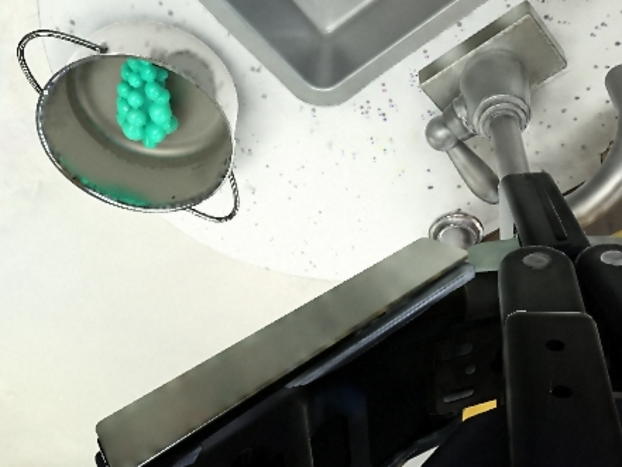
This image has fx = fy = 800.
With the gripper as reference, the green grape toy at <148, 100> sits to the left.
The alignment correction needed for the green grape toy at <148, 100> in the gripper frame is 18.5 cm left and 9.2 cm down.
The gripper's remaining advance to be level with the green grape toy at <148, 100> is 37.8 cm.
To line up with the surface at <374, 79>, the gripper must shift left.
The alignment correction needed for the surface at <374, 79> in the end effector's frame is 3.1 cm left and 8.6 cm down.
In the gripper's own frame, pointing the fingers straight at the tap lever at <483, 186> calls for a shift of 4.4 cm right and 15.0 cm down.
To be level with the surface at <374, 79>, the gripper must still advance 40.4 cm.
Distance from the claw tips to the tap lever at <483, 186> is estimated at 39.0 cm.
